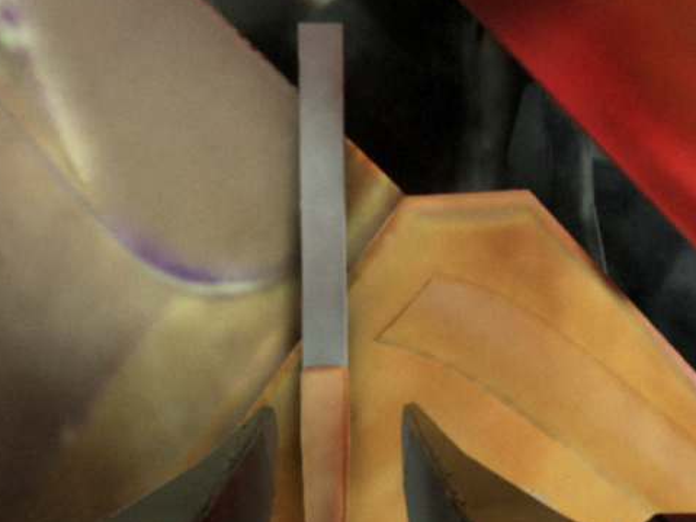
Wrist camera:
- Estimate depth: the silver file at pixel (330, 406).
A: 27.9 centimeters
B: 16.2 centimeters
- B: 16.2 centimeters
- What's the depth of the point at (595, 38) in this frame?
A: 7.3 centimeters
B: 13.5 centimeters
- B: 13.5 centimeters
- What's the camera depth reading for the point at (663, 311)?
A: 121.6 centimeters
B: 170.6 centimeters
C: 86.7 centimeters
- C: 86.7 centimeters
